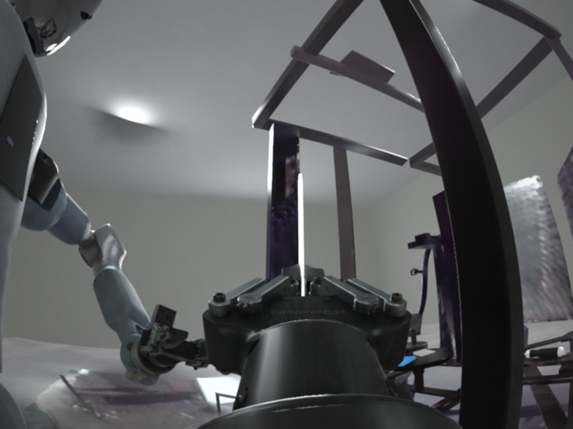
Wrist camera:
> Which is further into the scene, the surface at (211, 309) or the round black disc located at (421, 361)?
The round black disc located at (421, 361)
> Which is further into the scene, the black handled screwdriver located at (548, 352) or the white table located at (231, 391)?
The white table
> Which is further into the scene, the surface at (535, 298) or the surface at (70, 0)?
The surface at (535, 298)
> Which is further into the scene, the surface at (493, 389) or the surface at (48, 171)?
The surface at (48, 171)
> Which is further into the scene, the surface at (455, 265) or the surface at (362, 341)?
The surface at (455, 265)
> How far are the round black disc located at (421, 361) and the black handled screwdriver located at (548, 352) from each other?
Roughly 0.211 metres
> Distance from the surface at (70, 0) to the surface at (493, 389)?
Roughly 0.567 metres
